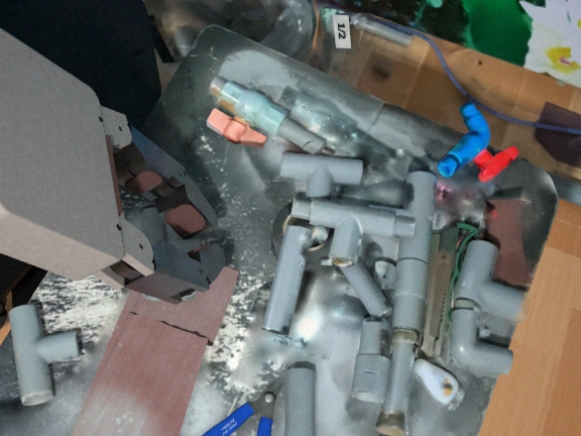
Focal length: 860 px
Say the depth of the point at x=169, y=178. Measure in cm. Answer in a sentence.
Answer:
Measured from the camera, the point at x=169, y=178 is 72.5 cm away.
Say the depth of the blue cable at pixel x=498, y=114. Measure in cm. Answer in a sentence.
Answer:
Measured from the camera, the blue cable at pixel x=498, y=114 is 129.1 cm away.
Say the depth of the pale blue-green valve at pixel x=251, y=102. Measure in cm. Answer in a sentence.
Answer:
Measured from the camera, the pale blue-green valve at pixel x=251, y=102 is 87.9 cm away.
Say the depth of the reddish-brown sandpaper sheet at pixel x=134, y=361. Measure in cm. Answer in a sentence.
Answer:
Measured from the camera, the reddish-brown sandpaper sheet at pixel x=134, y=361 is 77.3 cm away.
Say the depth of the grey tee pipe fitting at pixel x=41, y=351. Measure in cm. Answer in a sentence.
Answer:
Measured from the camera, the grey tee pipe fitting at pixel x=41, y=351 is 74.9 cm away.
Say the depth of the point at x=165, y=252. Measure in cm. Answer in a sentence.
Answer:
Measured from the camera, the point at x=165, y=252 is 66.4 cm away.
